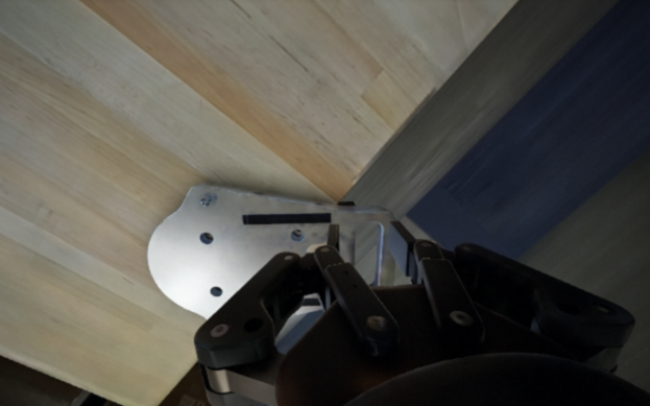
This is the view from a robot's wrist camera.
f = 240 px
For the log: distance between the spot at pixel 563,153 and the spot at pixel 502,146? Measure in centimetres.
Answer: Approximately 28.4 centimetres.
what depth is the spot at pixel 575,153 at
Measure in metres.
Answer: It's 1.036 metres away.
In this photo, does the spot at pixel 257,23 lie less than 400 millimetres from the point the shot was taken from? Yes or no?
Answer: yes
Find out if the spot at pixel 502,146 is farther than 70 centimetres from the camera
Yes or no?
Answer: yes
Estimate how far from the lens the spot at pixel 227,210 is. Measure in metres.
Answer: I'd say 0.253 metres.
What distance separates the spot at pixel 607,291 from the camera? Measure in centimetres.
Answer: Looks like 127.9 centimetres.
